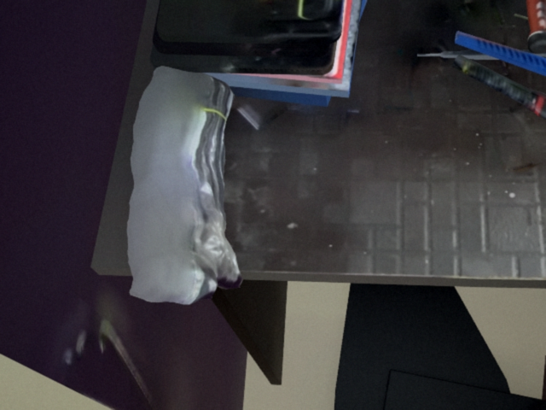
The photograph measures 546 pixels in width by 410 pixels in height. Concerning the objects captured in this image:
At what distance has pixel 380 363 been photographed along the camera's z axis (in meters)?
1.171

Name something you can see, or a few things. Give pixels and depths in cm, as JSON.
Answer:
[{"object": "plastic bag", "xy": [193, 122], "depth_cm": 51.5}, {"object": "silver screwdriver", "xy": [476, 54], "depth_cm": 54.9}]

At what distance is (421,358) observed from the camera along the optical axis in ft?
3.828

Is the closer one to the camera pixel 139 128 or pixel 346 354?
pixel 139 128

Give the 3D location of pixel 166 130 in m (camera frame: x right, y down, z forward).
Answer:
(-0.074, -0.052, 0.505)

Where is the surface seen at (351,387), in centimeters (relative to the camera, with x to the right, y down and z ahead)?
(12.6, 29.3, 116.2)

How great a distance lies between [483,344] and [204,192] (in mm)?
803

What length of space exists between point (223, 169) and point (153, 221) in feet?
0.257

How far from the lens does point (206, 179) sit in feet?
1.657

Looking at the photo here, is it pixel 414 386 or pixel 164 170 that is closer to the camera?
pixel 164 170

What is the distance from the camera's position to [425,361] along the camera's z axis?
1.164m

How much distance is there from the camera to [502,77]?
0.532 metres

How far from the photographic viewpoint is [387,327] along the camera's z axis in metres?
1.194

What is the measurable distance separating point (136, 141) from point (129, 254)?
0.287ft

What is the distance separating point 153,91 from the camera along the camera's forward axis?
0.518 m

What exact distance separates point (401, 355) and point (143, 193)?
2.594 feet

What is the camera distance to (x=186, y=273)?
17.98 inches

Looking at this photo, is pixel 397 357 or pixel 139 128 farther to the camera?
pixel 397 357
